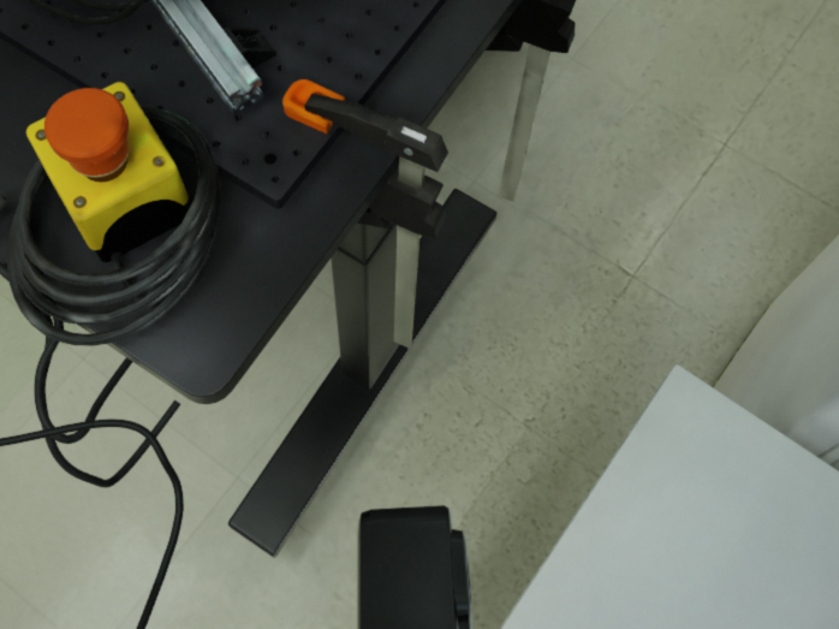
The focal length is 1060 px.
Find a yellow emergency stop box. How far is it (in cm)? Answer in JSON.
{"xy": [146, 200], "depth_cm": 67.4}
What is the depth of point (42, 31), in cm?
78.0
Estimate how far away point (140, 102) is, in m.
0.76
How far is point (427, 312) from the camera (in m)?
1.58
